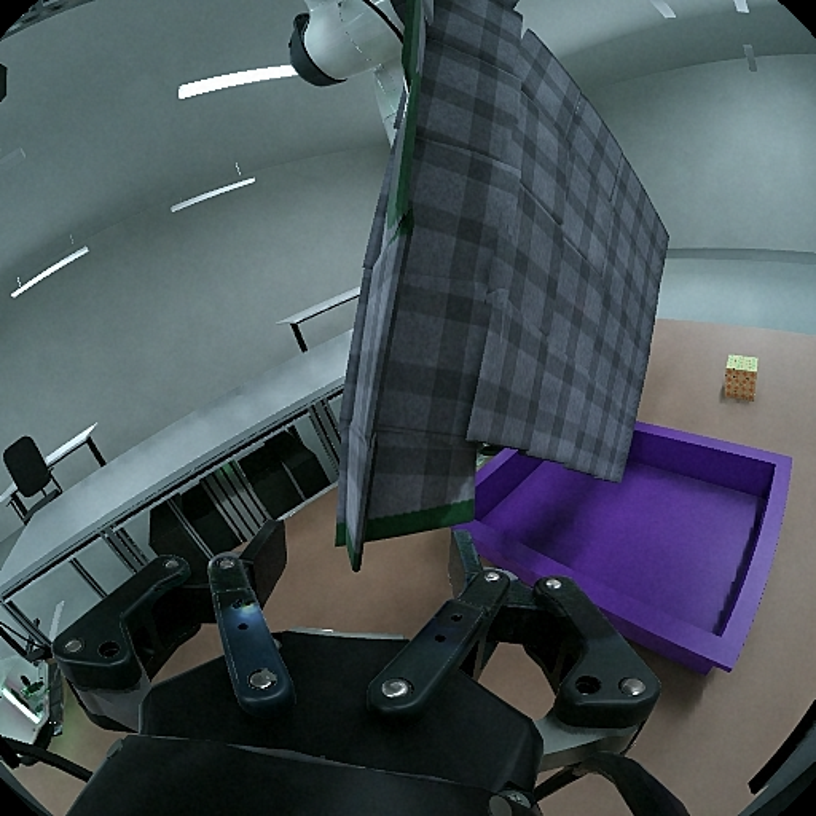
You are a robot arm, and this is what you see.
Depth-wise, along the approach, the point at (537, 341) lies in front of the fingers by 0.079 m.
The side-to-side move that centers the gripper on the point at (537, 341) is 0.100 m to the right.
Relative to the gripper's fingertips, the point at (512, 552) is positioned 0.128 m to the right, 0.113 m down and 0.190 m forward.
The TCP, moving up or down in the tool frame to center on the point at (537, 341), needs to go 0.092 m up.
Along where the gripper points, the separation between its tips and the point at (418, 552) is 0.310 m.
